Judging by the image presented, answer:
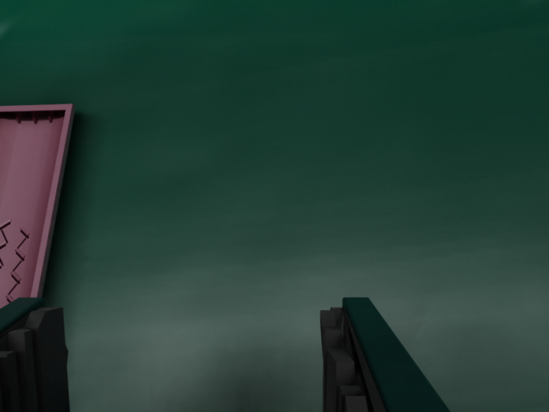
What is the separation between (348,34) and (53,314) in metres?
0.123

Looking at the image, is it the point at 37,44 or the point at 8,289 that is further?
the point at 37,44

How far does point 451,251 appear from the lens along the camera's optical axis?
133mm

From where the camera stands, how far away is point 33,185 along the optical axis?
140 mm

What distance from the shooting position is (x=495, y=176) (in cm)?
13.9

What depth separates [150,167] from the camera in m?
0.144

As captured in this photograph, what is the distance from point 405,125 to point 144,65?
83mm

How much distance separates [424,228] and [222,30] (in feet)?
0.289

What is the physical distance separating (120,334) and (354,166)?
78 mm

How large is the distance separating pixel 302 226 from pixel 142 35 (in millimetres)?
82

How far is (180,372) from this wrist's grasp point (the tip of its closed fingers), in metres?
0.052

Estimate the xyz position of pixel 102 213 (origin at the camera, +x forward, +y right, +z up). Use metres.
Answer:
(0.140, -0.049, -0.002)

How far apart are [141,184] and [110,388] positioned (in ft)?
0.180

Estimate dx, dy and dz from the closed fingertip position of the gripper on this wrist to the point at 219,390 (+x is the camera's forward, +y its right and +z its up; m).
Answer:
(0.046, -0.001, -0.020)

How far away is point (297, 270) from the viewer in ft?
0.436

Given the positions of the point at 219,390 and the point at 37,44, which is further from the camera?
the point at 37,44

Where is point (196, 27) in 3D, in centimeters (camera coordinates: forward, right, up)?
(16.0, -2.5, 5.7)

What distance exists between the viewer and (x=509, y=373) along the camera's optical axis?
0.402ft

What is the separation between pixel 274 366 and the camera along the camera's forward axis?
0.411 feet

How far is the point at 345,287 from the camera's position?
0.131 metres

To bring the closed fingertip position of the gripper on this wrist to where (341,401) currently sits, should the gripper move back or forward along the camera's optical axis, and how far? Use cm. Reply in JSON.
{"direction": "back", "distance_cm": 2.7}

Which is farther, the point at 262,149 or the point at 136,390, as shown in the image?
the point at 262,149

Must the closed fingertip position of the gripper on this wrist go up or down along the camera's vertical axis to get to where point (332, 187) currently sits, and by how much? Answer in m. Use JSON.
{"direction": "up", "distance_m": 0.031}

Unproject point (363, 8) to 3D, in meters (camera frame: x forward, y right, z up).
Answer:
(0.159, 0.029, 0.063)

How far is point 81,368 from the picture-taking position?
0.127 m
